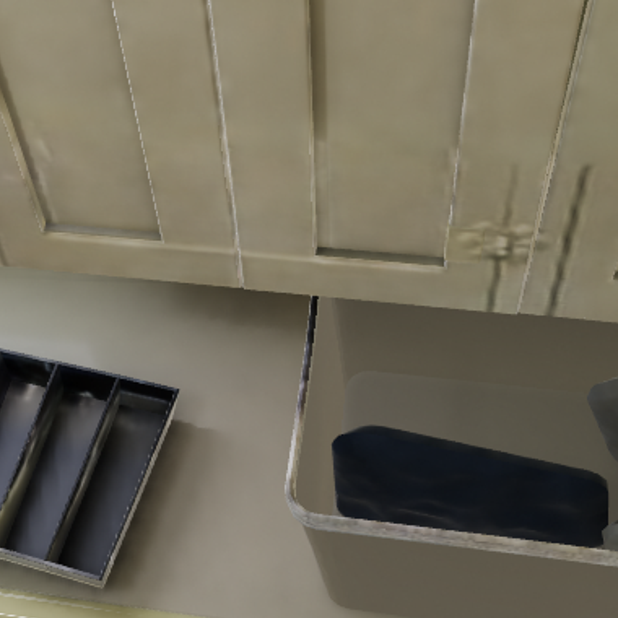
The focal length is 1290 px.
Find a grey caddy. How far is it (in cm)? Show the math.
Location: (21, 485)
Edge pixels: (1, 559), (58, 361)
Size in pixels = √((58 - 1)² + (559 - 361)²) = 206 px
True size ≈ 21.5 cm
Depth = focal length · true size / size in pixels = 1290 · 21.5 / 206 = 134.6 cm
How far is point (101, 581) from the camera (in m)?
1.22
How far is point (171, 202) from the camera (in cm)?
94.1
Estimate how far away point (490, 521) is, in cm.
117.3
